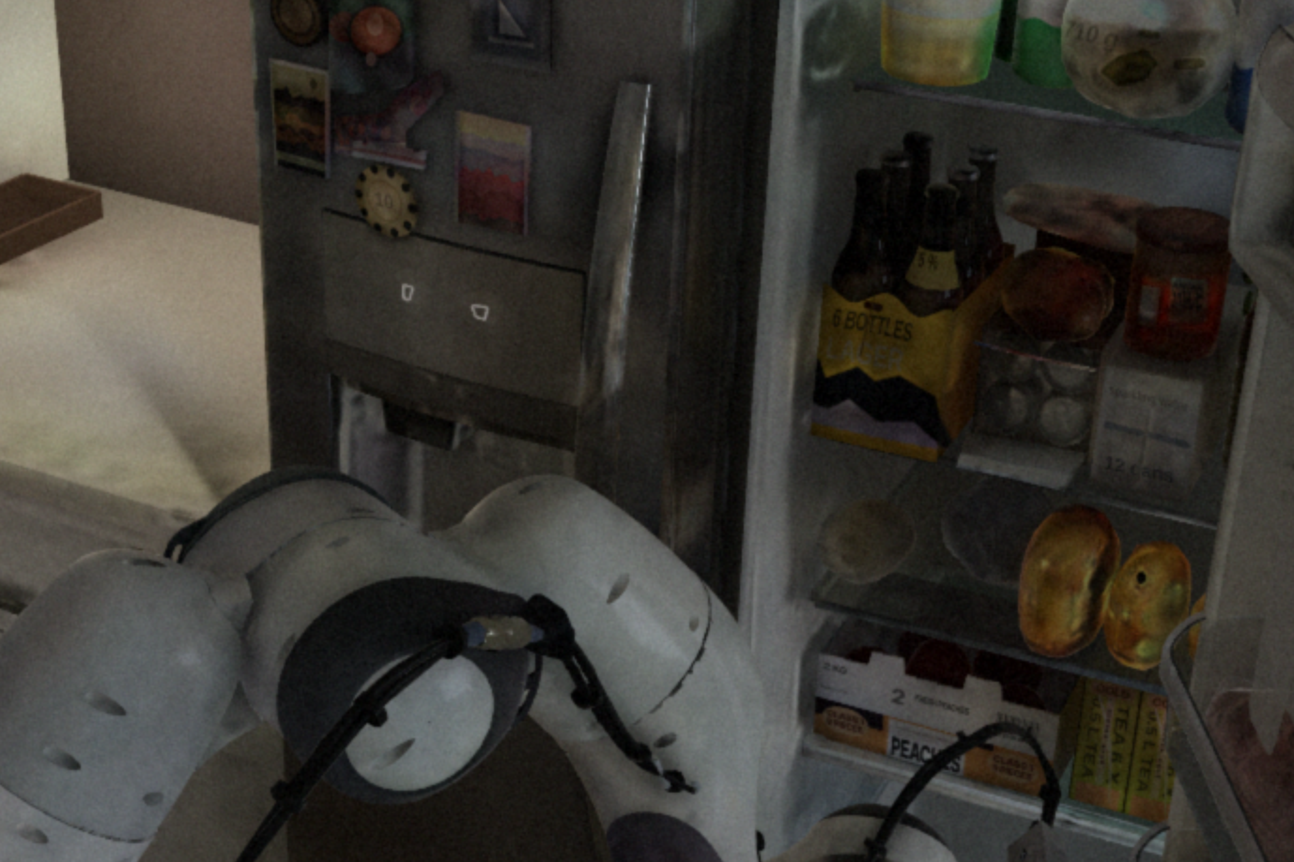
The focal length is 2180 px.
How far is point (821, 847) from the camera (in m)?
1.245
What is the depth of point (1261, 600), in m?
1.558
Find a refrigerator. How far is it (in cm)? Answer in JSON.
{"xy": [652, 241], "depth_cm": 165.0}
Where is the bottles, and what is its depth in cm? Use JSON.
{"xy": [891, 194], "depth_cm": 188.6}
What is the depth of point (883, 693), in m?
2.062
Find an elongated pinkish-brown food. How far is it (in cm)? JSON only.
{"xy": [1082, 207], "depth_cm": 191.8}
